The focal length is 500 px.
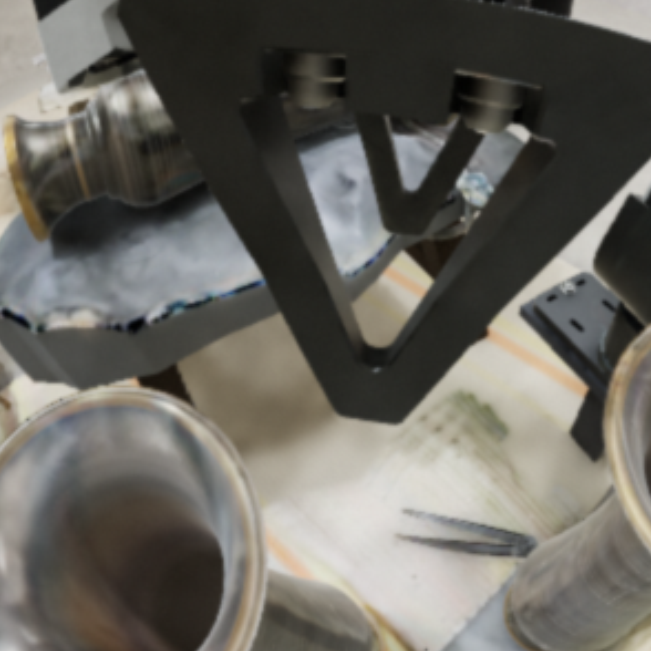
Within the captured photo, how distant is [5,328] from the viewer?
304 millimetres

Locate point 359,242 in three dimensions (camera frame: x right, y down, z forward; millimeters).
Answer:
(23, -57, 337)

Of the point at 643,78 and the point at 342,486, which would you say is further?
the point at 342,486

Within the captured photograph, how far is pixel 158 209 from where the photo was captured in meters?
0.33

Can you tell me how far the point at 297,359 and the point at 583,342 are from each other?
0.33 m

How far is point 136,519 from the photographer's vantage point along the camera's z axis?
17.1 centimetres

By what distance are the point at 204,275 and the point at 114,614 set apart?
21.3 cm

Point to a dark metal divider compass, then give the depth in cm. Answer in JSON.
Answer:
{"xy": [517, 543], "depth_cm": 39.4}

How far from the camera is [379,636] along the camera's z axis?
372 millimetres

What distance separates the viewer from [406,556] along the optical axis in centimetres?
41.5

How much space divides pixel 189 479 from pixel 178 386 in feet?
0.95

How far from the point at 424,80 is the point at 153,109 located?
273 mm

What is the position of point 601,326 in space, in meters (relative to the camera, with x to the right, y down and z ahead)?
(0.223, 0.005, 0.362)

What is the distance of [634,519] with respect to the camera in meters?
0.10

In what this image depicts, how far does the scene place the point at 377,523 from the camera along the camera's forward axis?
0.44 meters

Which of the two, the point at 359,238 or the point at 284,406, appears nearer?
the point at 359,238

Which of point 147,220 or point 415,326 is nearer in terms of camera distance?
point 415,326

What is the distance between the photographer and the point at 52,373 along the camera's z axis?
1.115 ft
